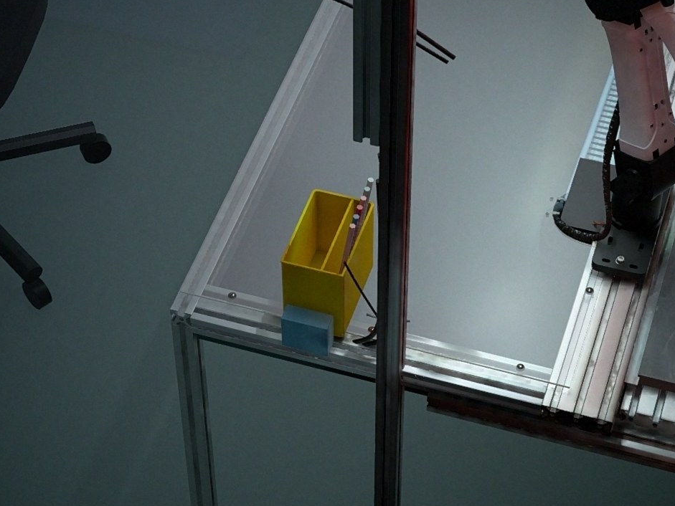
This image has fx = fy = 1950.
For this image, is the small carton seen at [293, 330] less than 1.6m away from the camera? -> no
What's the range from the camera to the surface at [384, 347]? -> 2.34m
distance from camera to the surface at [380, 188]? -> 2.14m
Distance of the surface at [564, 425] from the lens? -> 2.37m
From the camera, how far is the surface at [621, 17]? -> 2.27m
